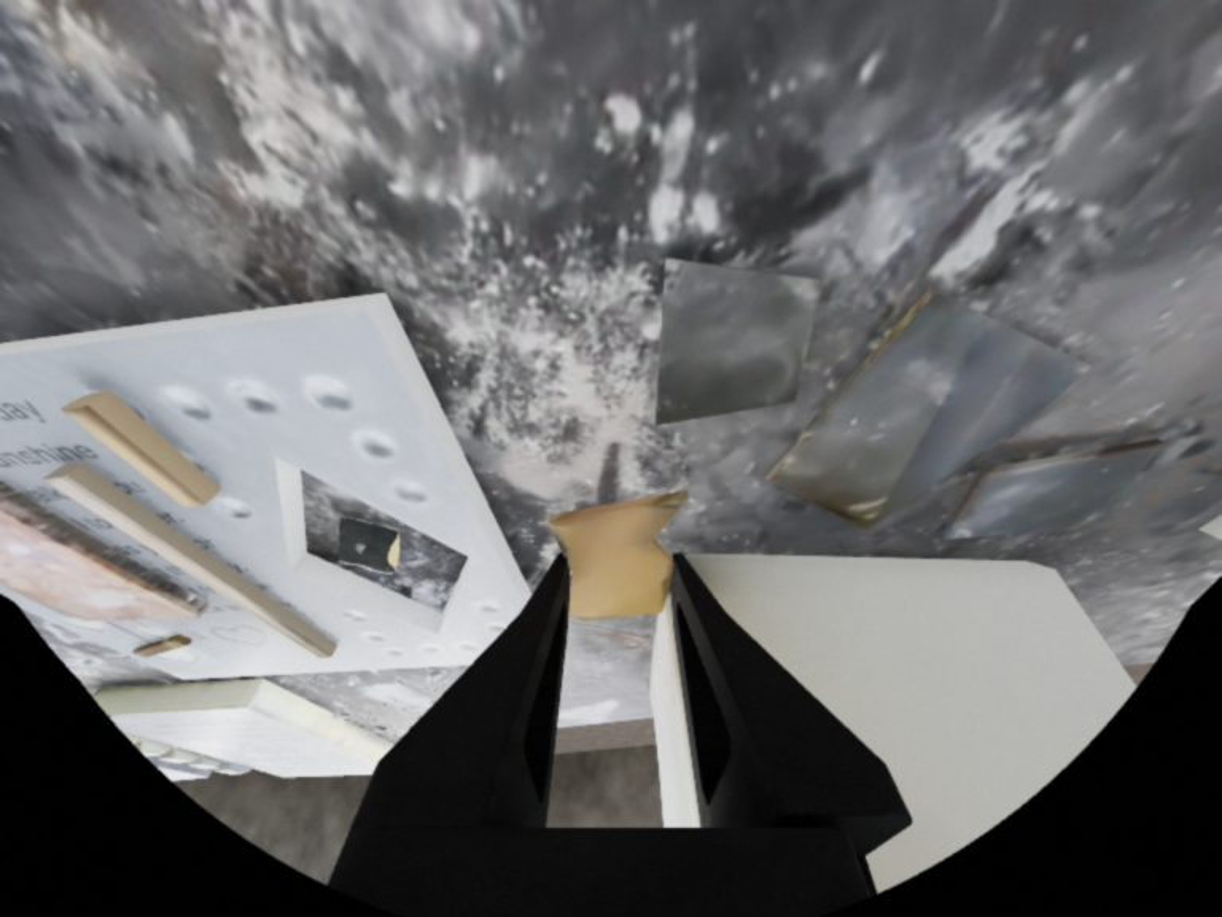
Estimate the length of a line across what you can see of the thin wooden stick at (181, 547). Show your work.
Physical size ≈ 15.4 cm
Edges: (58, 468), (336, 647)
Size in pixels = √((336 − 58)² + (647 − 468)²) = 331 px
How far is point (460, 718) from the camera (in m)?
0.068
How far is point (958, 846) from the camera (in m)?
0.115
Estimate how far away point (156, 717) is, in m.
0.319
